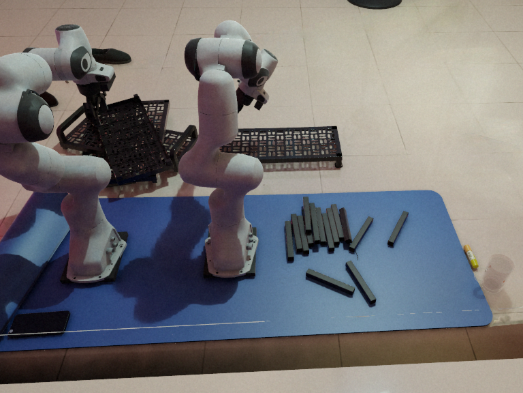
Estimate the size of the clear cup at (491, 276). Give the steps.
Actual size ≈ 13.0 cm
Endpoints: (482, 286), (510, 259)
Apparent size = √((510 - 482)² + (286 - 259)²) = 39 px
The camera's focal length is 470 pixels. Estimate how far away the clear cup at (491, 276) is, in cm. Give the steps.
Depth = focal length · actual size / apparent size = 470 · 13.0 / 39 = 156.7 cm
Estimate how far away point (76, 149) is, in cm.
198.4
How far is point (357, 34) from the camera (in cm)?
288.4
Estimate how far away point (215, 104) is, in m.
1.258
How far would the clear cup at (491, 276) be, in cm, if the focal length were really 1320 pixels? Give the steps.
Depth = focal length · actual size / apparent size = 1320 · 13.0 / 39 = 440.0 cm
